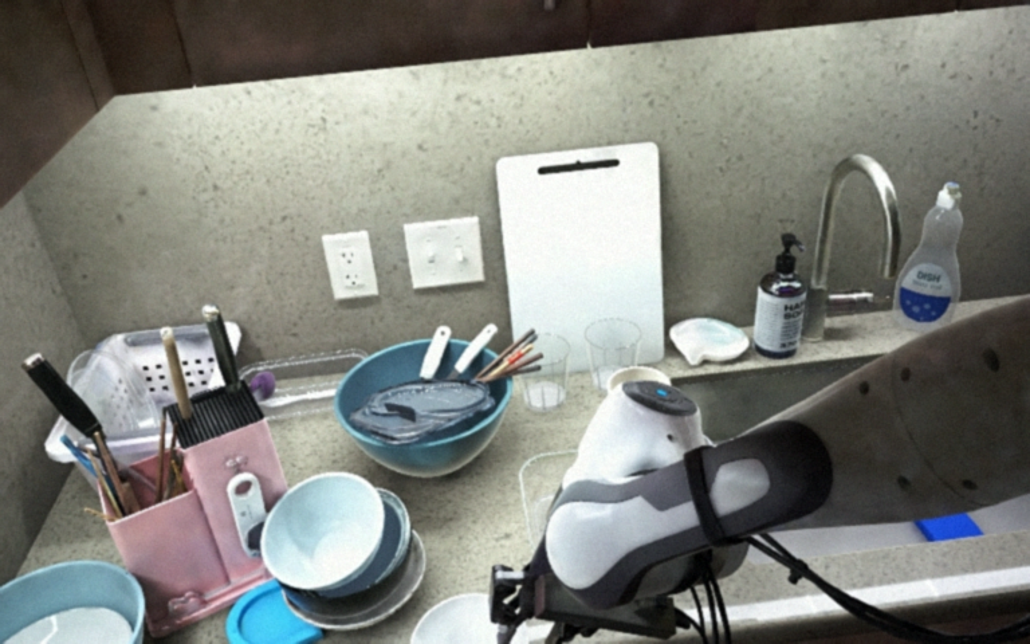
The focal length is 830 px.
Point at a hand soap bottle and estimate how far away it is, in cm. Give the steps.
Pixel: (781, 298)
Edges: (774, 359), (788, 233)
Apparent span = sqrt((788 - 774)^2 + (359 - 233)^2) = 127 px
Physical span: about 21.6 cm
Depth = focal length * physical span / apparent span = 830 * 21.6 / 127 = 141.2 cm
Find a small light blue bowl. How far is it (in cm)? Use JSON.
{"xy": [323, 556], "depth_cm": 102.1}
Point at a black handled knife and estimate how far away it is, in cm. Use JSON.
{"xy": [234, 379], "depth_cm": 99.0}
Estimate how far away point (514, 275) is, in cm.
132.5
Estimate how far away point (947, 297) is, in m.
1.377
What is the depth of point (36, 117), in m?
0.697
